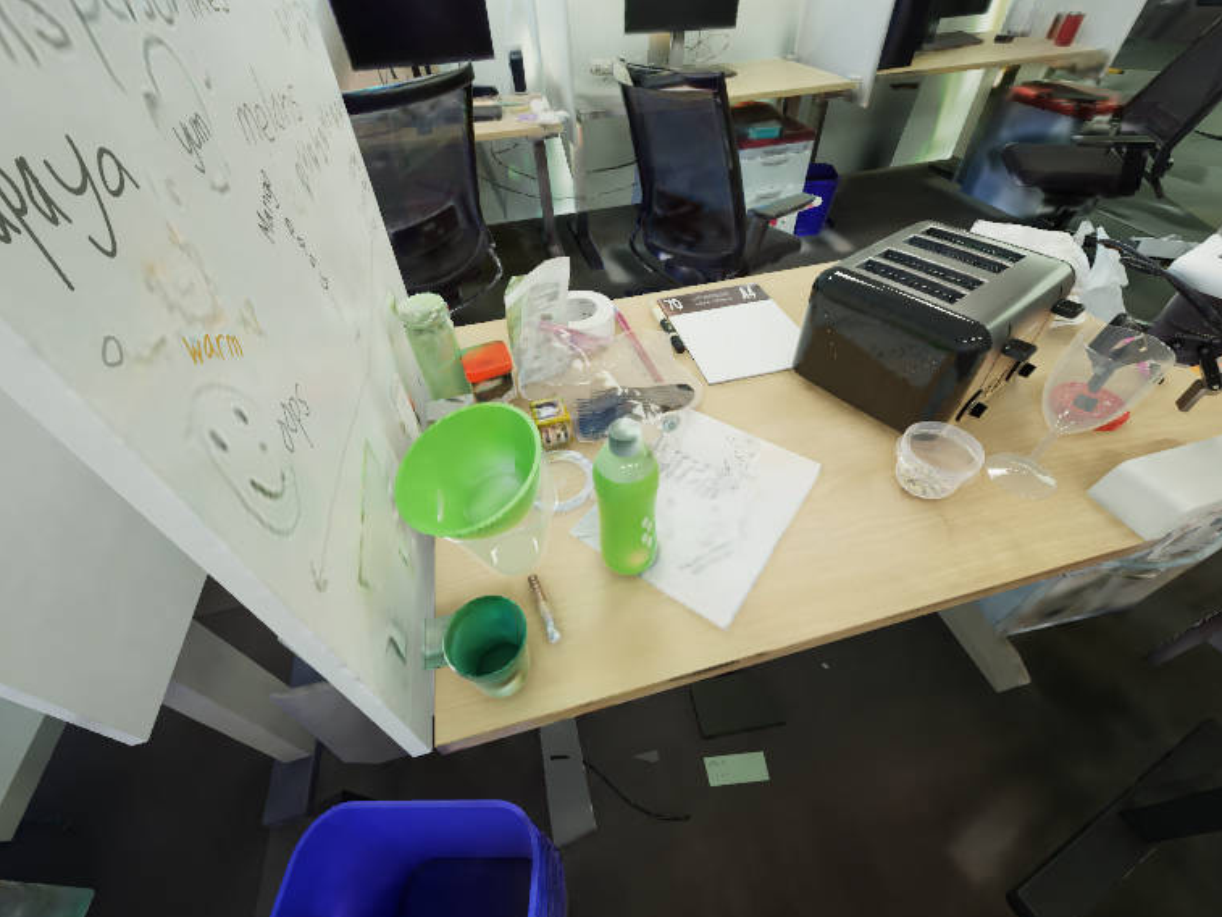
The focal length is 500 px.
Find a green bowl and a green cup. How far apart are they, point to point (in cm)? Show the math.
Green bowl: at (456, 449), depth ~ 54.0 cm
Green cup: at (499, 646), depth ~ 52.9 cm
Gap in the image plane ~ 21.4 cm
Depth gap = 54.0 - 52.9 = 1.1 cm
Straight-line distance = sqrt(gap in the image plane**2 + depth gap**2) = sqrt(21.4**2 + 1.1**2) = 21.4 cm
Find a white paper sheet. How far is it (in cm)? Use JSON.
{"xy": [698, 527], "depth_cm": 62.5}
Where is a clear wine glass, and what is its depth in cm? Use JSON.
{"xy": [1093, 365], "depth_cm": 51.0}
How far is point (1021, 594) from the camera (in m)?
1.12
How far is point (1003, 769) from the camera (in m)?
1.05
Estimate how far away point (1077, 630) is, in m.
1.24
